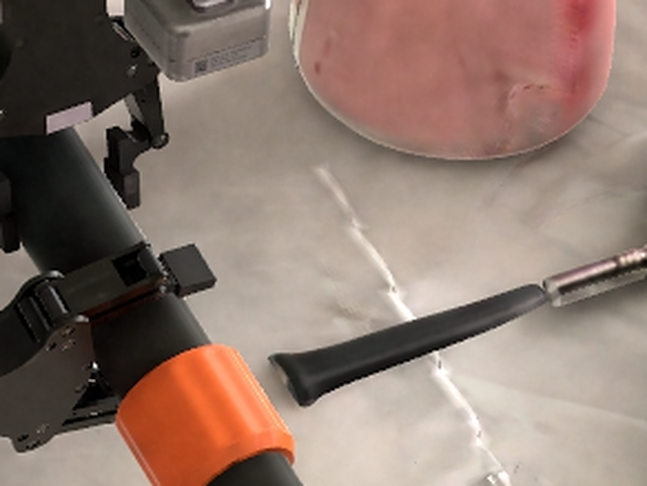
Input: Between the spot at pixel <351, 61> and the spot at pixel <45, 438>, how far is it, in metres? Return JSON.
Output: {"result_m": 0.38}
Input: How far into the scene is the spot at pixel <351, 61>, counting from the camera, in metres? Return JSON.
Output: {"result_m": 1.72}
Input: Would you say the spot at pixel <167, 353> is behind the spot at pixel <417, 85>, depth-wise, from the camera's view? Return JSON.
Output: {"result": false}
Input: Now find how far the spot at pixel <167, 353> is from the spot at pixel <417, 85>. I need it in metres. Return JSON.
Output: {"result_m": 0.38}
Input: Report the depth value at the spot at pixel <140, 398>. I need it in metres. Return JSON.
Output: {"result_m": 1.36}
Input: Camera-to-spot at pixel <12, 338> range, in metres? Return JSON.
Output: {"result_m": 1.34}
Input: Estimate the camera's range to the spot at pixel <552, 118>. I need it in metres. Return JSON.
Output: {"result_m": 1.73}
